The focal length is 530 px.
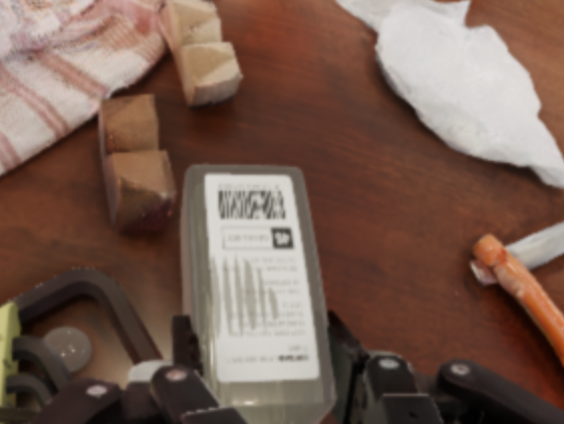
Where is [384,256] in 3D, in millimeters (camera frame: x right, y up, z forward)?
(45, -19, 233)

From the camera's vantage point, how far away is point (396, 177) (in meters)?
0.26

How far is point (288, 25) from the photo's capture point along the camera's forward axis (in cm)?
31.2

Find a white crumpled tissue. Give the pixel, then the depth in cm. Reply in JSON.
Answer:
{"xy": [492, 113], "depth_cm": 27.9}

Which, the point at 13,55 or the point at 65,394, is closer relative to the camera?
the point at 65,394

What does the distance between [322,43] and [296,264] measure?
0.614 feet

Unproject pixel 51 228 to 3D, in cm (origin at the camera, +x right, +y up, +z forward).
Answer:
(-9.5, -0.5, 20.6)

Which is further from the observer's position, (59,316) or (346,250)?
(346,250)

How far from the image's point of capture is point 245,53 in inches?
11.39

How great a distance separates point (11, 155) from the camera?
0.709 ft

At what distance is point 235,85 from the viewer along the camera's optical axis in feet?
0.82

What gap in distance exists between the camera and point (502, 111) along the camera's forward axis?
28.2 cm

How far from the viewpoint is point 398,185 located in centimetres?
25.7

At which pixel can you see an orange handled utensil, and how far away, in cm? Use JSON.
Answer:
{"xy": [510, 276], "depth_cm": 22.7}

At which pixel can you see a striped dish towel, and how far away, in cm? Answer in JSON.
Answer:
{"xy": [49, 37], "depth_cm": 25.2}

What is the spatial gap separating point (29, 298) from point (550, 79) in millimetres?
363

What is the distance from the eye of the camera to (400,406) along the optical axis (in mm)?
101

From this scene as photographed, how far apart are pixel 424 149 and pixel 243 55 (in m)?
0.11

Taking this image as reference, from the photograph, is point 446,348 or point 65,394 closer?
point 65,394

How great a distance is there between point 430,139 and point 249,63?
0.344ft
